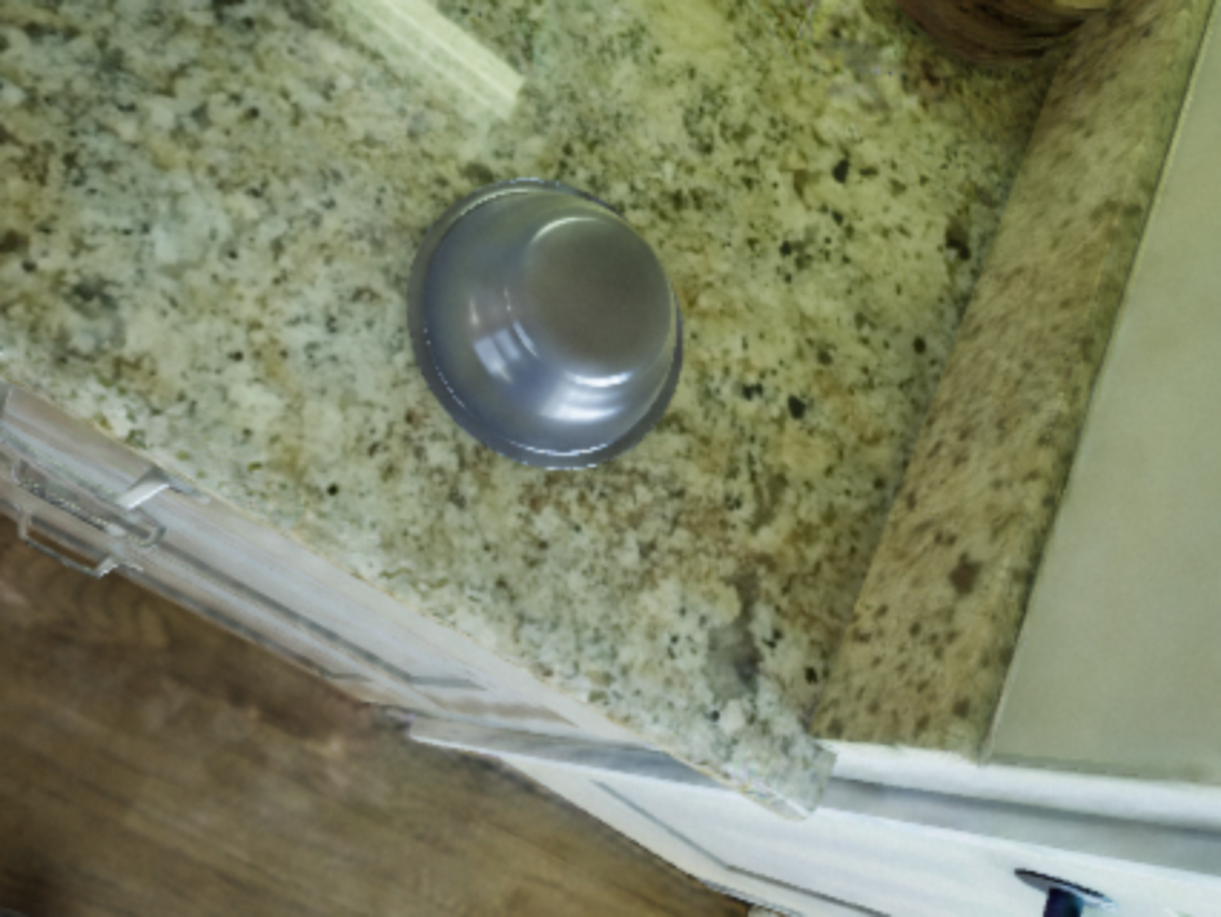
Question: Edge to edge, how wide is the silver metal bowl at (517, 302)? No need to be exact.
Answer: Approx. 14 cm

Question: Find the distance between the silver metal bowl at (517, 302) and the camera. No need to be exact.
Answer: Approx. 46 cm

